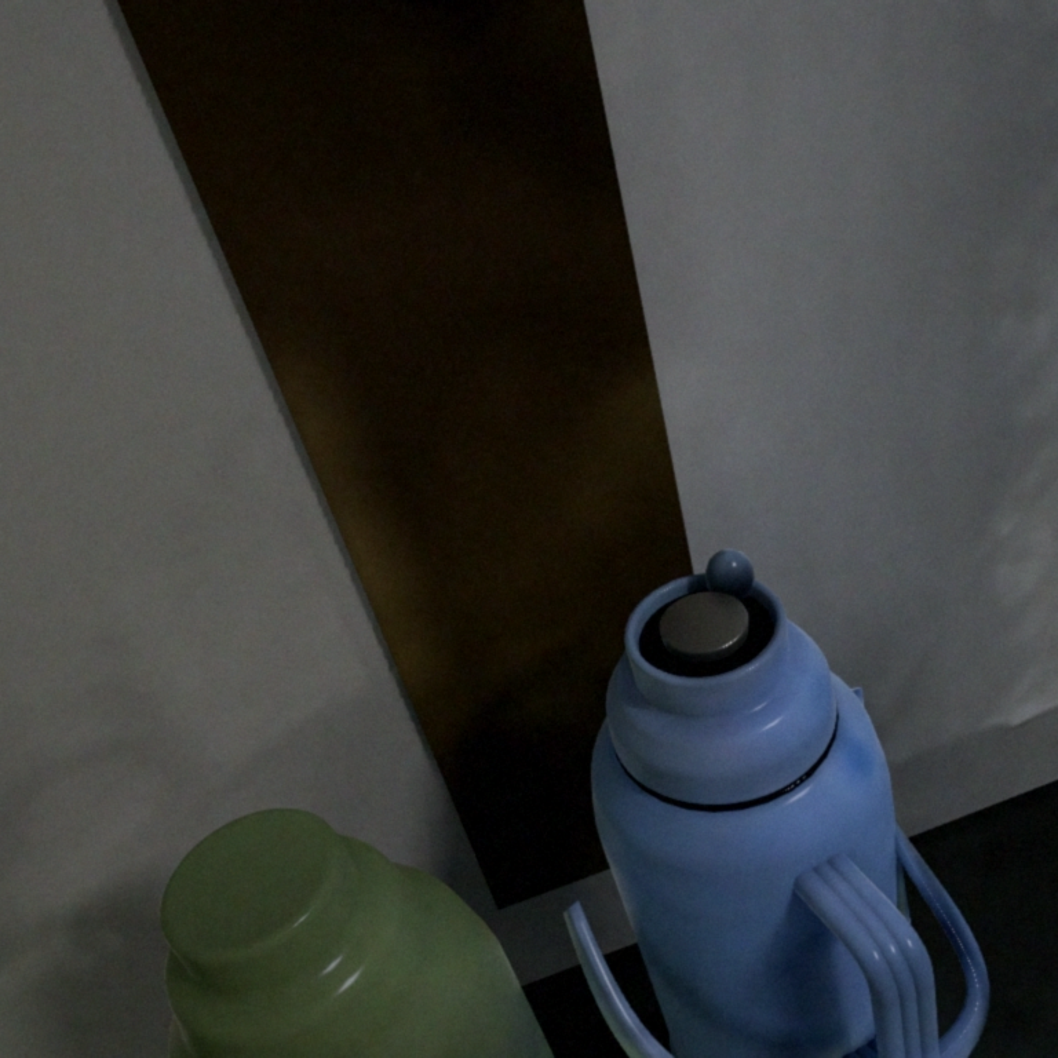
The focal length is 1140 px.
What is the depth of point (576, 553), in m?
0.624
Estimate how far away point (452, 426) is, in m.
0.560
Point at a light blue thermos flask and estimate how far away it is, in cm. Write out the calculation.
Location: (812, 933)
Opposite edges: (567, 927), (891, 782)
Span in pixels = sqrt((891 - 567)^2 + (927 - 782)^2) = 355 px
Real span ≈ 16.8 cm
Depth = focal length * real span / span in pixels = 1140 * 16.8 / 355 = 53.9 cm
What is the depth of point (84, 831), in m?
0.630
